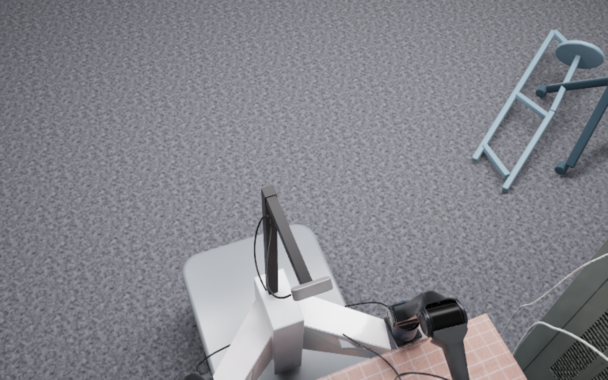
How far back from the lens is the surface at (492, 289)? A rough figure will do. Around 2.8 m
Which one is more distant from the lens: the surface at (549, 237) or the surface at (126, 358)? The surface at (549, 237)
For this image, determine the depth of the surface at (503, 305). A rough figure will do. Around 2.7 m
From the surface at (549, 237), how far is the surface at (503, 305)? A rough figure will do. Around 0.5 m
From the camera, how far is the surface at (495, 226)? A rough figure will do. Around 2.9 m
Find the distance between the surface at (113, 340) and the camera. A rough figure will do. Around 2.6 m
What distance separates the surface at (126, 358) from the surface at (113, 340)? A rough figure will do. Around 0.1 m
